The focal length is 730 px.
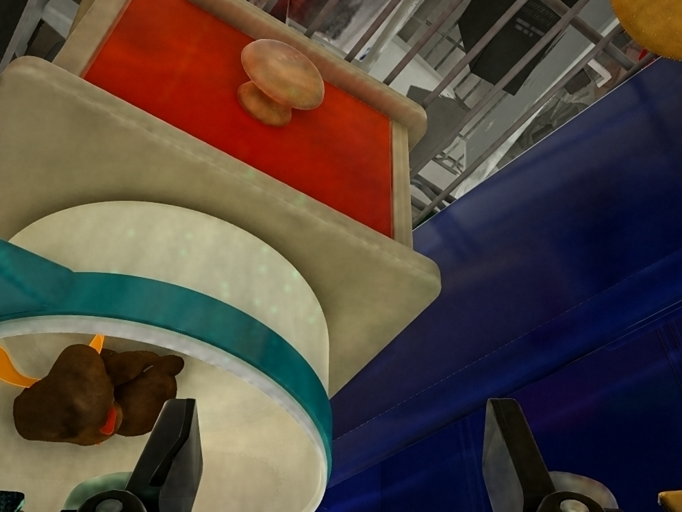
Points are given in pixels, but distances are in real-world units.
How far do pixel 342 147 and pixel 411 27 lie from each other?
0.66m

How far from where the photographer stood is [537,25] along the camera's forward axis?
0.78 metres

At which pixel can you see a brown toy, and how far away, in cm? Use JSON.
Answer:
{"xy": [131, 391], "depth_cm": 25.9}

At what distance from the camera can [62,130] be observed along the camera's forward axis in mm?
211

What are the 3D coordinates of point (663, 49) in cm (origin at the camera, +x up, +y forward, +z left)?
(7.1, 24.9, -11.0)

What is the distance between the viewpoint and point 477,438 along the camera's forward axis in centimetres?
40.0

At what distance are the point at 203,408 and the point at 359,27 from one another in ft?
1.61

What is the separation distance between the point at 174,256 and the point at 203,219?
2.0 cm

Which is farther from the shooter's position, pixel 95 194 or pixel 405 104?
pixel 405 104

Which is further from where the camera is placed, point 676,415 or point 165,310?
point 676,415

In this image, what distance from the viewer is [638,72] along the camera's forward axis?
30.6cm

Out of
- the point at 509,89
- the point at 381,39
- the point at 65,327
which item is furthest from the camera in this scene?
the point at 509,89

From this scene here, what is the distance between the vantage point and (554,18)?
0.78 m

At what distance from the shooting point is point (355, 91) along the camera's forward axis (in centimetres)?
31.3

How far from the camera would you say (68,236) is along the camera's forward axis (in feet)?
0.69

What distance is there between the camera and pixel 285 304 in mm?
220

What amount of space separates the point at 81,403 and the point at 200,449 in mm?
85

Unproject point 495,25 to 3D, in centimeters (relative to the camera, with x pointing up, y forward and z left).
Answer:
(9.5, 30.0, -6.4)
